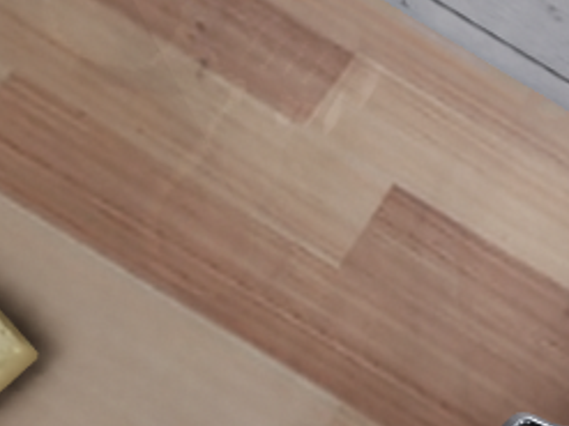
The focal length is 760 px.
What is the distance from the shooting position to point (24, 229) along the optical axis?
0.694 ft

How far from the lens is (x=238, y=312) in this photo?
20.2 centimetres

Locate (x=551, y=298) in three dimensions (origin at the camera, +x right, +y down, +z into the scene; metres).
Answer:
(0.073, 0.023, 0.201)

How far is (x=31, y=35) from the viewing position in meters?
0.232

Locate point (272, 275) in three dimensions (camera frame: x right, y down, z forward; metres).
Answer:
(-0.002, 0.016, 0.206)

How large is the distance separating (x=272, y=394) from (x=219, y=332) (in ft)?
0.069

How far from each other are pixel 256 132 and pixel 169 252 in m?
0.041

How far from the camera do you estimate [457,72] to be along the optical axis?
8.94 inches

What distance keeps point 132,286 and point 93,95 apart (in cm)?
5.6

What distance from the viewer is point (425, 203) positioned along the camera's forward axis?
8.35 inches

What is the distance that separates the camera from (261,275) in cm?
20.6

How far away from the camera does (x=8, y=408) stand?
0.195 metres

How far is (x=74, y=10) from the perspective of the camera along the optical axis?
23.5 cm

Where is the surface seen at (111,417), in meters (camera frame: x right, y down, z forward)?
(-0.040, 0.050, 0.194)

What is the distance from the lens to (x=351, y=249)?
0.681 ft

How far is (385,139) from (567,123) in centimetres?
5.6

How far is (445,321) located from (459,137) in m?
0.055

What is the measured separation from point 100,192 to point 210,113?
0.036m

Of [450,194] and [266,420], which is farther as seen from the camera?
[450,194]

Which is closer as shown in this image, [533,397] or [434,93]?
[533,397]

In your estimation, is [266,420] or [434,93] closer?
[266,420]
